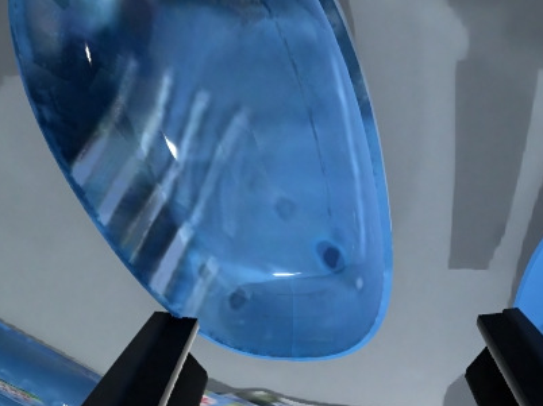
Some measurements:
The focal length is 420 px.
**Question:** Estimate how far from the lens the blue soap dish at pixel (x=212, y=196) is. Reply in plain English.
**Answer:** Maybe 0.098 m.

**Question:** Between the blue soap dish at pixel (x=212, y=196) and pixel (x=201, y=372), what's the distance? Reply in plain English.
**Answer:** approx 0.049 m

**Question:** Is pixel (x=258, y=269) nearer to the point the photo was taken from than pixel (x=184, y=158)? True or false?
**Answer:** False.

**Question:** Give the depth of pixel (x=77, y=58) relative to the camera. Reply in plain English.
**Answer:** Roughly 0.070 m from the viewpoint.

**Question:** Between pixel (x=184, y=158) and pixel (x=143, y=74), what's the distance? Reply in plain English.
**Answer:** Straight line: 0.021 m.

**Question:** Which one is closer up, pixel (x=120, y=3) or pixel (x=201, y=372)? Reply in plain English.
**Answer:** Pixel (x=120, y=3).

